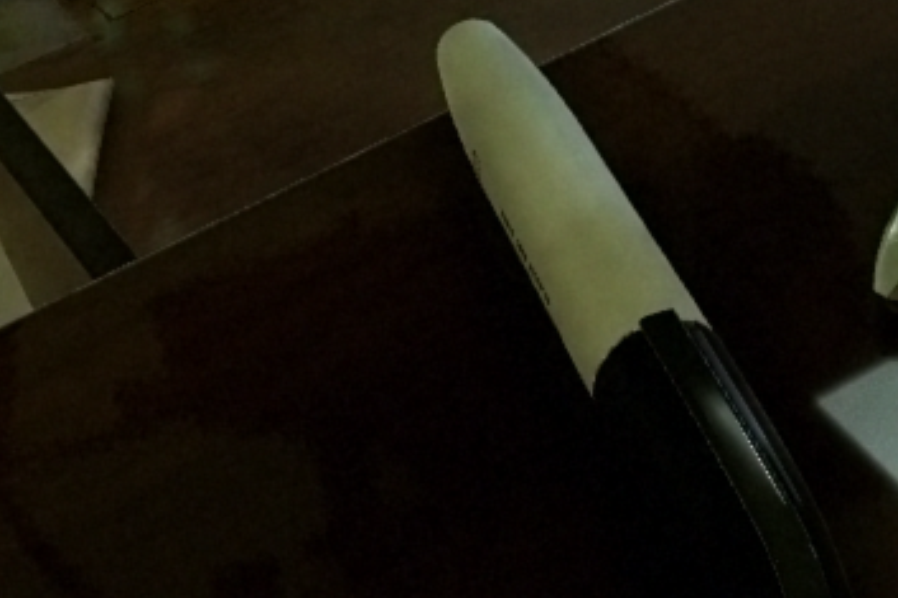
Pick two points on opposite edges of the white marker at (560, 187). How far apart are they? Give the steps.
True size ~ 1.7 cm
Opposite edges: (501, 223), (603, 163)
Size in the image = sqrt((603 - 501)**2 + (223 - 163)**2) = 118 px
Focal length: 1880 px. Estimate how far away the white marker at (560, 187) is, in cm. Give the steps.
Depth = focal length * true size / size in the image = 1880 * 1.7 / 118 = 27.1 cm
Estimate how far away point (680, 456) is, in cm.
22.5
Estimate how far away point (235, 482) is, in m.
0.256
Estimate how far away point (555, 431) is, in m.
0.255
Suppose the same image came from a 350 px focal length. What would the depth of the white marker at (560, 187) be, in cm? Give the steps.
Depth = focal length * true size / size in the image = 350 * 1.7 / 118 = 5.0 cm
